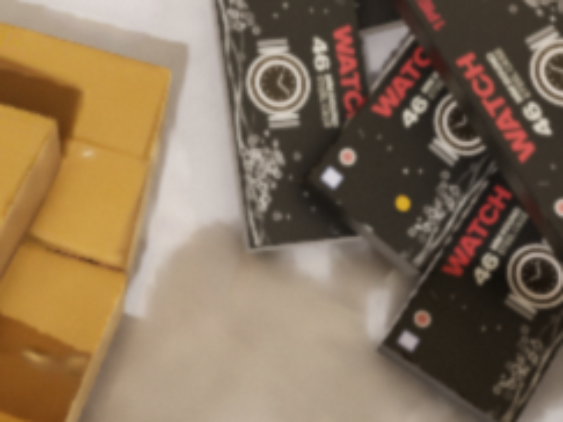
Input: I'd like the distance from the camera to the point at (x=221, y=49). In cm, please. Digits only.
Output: 62.5
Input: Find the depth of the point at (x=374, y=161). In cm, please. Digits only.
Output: 60.6
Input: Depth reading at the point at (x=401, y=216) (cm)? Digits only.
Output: 60.5
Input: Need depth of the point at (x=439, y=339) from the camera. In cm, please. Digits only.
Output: 60.1
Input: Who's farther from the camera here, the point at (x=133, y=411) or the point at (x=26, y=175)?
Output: point at (x=133, y=411)
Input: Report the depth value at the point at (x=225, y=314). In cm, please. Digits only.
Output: 60.4
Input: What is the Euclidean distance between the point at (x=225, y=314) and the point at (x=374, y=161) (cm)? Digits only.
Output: 12.0
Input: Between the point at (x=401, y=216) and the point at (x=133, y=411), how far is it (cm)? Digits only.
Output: 18.4
